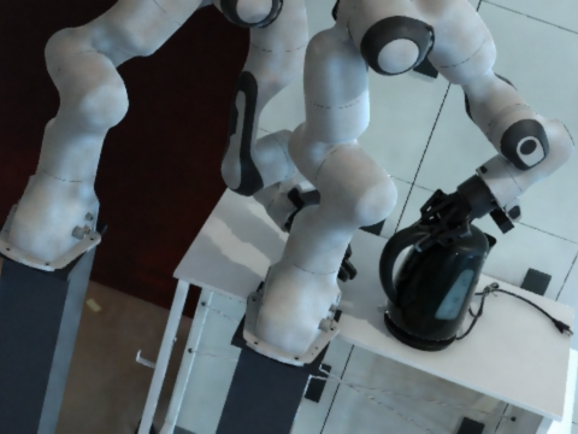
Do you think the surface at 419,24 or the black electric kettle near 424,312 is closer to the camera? Pretty sure it's the surface at 419,24.
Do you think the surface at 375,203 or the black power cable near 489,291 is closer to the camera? Pretty sure it's the surface at 375,203.
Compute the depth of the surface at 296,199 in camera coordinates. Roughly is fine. Approximately 9 ft.
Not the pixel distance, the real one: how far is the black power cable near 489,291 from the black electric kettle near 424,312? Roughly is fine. Estimated: 1 ft.
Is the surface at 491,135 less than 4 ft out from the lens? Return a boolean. false
